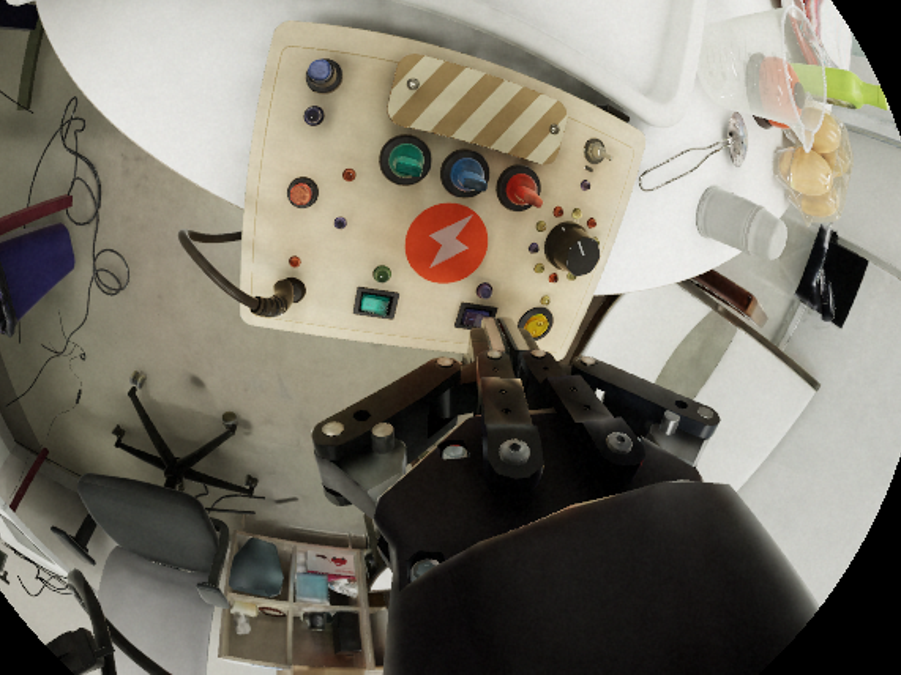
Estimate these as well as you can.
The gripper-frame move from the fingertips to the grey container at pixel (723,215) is 183 millimetres to the right, 70 millimetres up and 46 millimetres forward.
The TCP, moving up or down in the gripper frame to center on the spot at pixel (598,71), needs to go 135 millimetres up.
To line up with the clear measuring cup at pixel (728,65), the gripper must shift right.
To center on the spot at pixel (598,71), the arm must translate right.
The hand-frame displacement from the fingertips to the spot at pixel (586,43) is 56 millimetres to the right, 161 millimetres up and 33 millimetres forward.
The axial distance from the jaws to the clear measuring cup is 14 millimetres.
